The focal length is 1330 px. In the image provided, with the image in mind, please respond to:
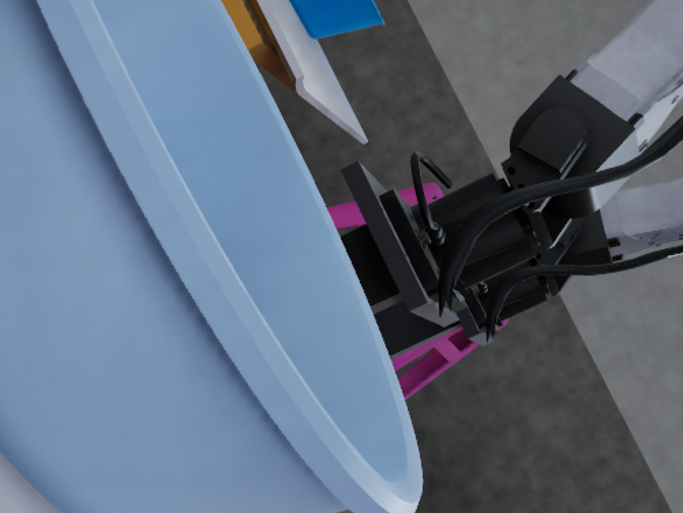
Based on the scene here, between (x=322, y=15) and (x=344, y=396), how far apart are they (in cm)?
95.4

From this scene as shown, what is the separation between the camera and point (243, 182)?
0.404 meters

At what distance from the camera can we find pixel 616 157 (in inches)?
34.89

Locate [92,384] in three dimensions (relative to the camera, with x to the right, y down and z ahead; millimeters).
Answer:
(-44, 23, 236)

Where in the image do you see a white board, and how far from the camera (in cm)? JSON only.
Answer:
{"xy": [314, 63], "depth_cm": 118.0}

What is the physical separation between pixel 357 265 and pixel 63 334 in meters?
0.664

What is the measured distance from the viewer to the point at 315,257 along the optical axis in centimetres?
39.6

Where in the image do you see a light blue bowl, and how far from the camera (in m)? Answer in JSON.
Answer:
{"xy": [101, 309], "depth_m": 0.227}

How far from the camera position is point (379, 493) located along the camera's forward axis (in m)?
0.263

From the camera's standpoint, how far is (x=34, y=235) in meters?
0.224

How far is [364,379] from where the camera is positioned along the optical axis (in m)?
0.366

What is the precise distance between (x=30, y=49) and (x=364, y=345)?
0.178m

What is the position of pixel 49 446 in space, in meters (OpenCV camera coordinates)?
(-0.055, 0.036, 0.246)

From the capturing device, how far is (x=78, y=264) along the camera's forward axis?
0.736 feet

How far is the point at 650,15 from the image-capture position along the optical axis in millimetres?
903
